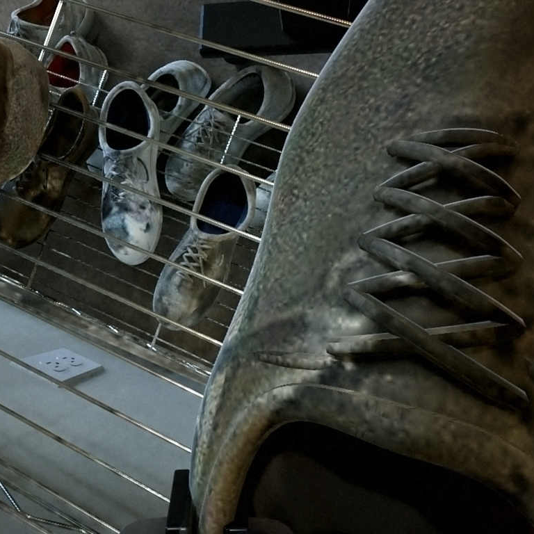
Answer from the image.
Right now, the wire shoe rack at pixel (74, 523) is 17.4 cm from the gripper tips.
